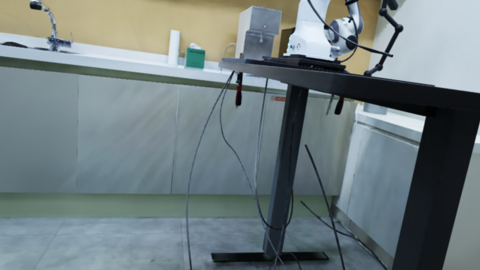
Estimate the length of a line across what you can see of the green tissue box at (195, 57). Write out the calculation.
Real size ≈ 13.3 cm
Opposite edges: (184, 56), (204, 59)
Apparent size = √((204 - 184)² + (59 - 56)²) = 20 px
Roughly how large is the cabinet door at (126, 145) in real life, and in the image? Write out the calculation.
Real size ≈ 59.4 cm
Opposite edges: (126, 193), (128, 79)
Apparent size = √((128 - 126)² + (193 - 79)²) = 114 px
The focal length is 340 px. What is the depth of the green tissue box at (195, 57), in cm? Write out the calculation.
Distance = focal length × real size / apparent size = 340 × 13.3 / 20 = 226.1 cm
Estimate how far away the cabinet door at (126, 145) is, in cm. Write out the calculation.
Distance = focal length × real size / apparent size = 340 × 59.4 / 114 = 177.2 cm
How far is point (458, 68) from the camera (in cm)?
185.9
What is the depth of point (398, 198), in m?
1.63
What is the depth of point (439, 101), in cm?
45.0
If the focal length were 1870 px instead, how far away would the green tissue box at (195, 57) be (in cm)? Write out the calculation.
Distance = focal length × real size / apparent size = 1870 × 13.3 / 20 = 1243.5 cm
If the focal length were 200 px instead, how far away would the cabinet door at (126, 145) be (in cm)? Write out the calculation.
Distance = focal length × real size / apparent size = 200 × 59.4 / 114 = 104.2 cm
